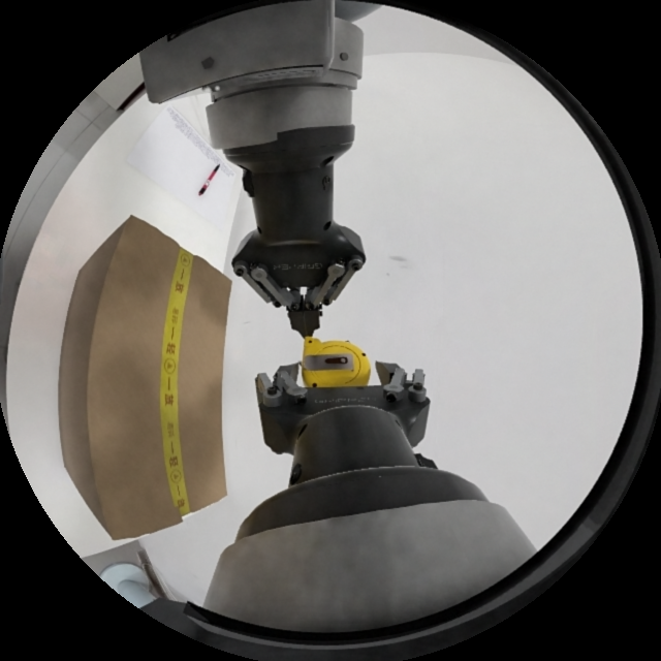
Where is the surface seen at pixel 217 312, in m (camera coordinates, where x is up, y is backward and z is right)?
(0.020, -0.237, -0.125)

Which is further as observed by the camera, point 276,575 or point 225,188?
point 225,188

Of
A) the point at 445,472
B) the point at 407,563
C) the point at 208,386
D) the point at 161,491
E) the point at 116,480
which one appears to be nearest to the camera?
the point at 407,563

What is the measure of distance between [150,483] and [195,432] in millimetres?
72

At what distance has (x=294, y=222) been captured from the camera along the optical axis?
0.113m

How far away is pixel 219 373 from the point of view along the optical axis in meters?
0.234

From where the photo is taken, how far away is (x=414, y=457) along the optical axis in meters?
0.065

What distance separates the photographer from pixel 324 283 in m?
0.158

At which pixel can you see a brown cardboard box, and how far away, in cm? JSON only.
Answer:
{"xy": [165, 469], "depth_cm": 13.9}

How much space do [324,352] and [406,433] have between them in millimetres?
118

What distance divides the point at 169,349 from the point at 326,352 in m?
0.141

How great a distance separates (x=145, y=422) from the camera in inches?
5.24

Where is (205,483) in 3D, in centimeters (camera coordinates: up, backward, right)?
(-15.7, -17.9, -12.9)

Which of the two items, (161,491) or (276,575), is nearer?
(276,575)

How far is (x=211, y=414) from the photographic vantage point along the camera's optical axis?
0.212 m

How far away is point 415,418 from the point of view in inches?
4.06

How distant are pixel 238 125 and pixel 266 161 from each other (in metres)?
0.022

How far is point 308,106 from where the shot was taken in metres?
0.061
